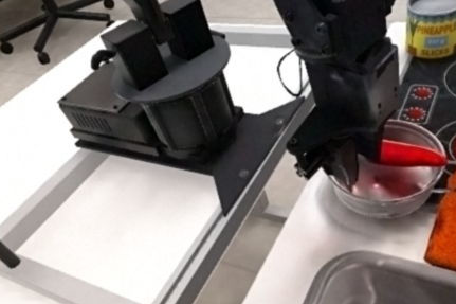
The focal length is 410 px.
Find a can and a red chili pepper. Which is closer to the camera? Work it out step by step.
Can: at (424, 36), depth ≈ 45.8 cm
Red chili pepper: at (425, 157), depth ≈ 32.0 cm
Depths: 32.0 < 45.8
Closer: red chili pepper
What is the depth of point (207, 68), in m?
0.373
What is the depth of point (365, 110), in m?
0.227
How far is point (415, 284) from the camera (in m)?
0.302
